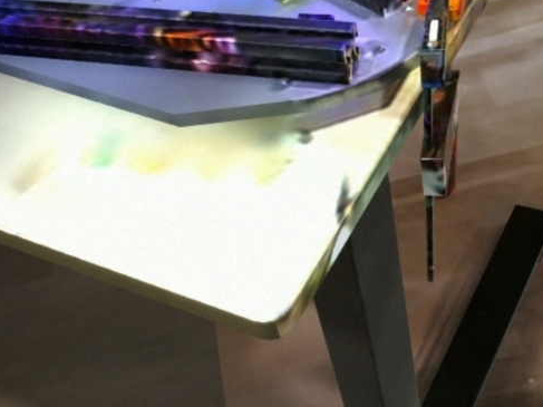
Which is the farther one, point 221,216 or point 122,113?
point 122,113

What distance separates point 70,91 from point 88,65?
2.0cm

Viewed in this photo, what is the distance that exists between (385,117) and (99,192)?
0.545ft

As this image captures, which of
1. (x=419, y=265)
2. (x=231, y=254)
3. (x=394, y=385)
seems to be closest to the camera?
(x=231, y=254)

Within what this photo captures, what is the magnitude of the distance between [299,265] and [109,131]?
161 millimetres

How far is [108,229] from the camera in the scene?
1.586 feet

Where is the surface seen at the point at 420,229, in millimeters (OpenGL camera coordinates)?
(249, -43, -1467)

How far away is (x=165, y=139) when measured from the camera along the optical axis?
0.519 metres

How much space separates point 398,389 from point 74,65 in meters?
0.502

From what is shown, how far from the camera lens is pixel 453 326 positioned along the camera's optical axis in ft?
4.393

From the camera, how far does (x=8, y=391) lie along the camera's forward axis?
1420 mm

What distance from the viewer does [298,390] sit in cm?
132.1

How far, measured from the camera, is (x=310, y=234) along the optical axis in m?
0.454

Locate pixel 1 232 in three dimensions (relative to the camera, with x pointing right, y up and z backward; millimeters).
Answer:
(-152, -16, -501)

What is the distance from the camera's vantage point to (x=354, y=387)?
2.833 feet

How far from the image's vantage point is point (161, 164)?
0.507m

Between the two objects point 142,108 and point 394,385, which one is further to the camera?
point 394,385

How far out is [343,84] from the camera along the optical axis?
0.503 metres

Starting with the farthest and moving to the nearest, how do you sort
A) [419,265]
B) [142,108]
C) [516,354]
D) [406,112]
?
1. [419,265]
2. [516,354]
3. [142,108]
4. [406,112]

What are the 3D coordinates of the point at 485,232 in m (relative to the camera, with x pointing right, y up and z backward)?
(0.351, -0.047, -1.437)

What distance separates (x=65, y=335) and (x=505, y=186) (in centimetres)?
77.9

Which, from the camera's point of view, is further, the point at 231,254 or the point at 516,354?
the point at 516,354

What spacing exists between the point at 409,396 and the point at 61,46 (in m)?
0.562
